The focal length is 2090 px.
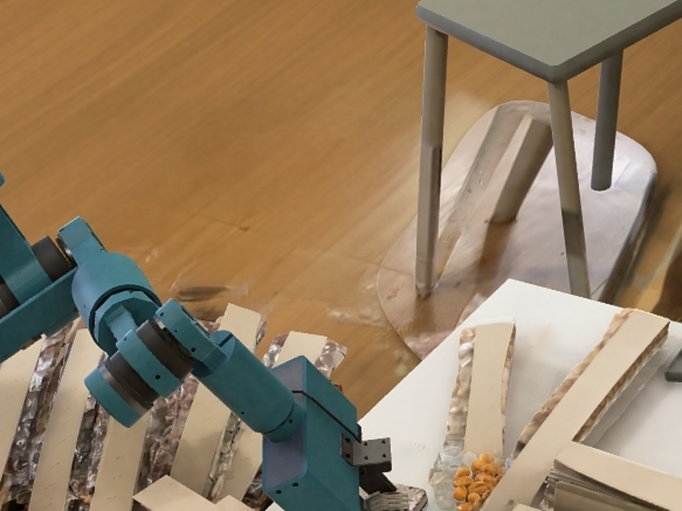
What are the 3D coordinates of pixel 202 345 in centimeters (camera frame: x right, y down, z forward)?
(-11.3, 7.4, 171.7)

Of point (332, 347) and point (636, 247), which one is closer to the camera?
point (332, 347)

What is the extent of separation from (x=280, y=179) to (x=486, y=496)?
61.57 inches

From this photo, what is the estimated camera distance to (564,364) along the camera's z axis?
7.028ft

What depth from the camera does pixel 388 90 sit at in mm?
3655

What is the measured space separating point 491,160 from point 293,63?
0.596 m

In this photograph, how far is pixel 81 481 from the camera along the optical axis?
2174 millimetres

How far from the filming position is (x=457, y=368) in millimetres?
2172

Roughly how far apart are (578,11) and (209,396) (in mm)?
892

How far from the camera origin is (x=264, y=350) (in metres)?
3.067

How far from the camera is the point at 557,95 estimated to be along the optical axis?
8.871ft

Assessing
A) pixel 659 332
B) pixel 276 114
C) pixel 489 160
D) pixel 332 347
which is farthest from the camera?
pixel 276 114

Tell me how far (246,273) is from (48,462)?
1.084 meters

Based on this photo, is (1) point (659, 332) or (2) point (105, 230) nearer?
(1) point (659, 332)

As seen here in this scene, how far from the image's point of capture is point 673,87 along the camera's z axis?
11.383 ft

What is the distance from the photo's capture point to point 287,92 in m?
3.723

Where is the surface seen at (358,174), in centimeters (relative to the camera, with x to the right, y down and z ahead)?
(2.9, -13.3, 343.5)
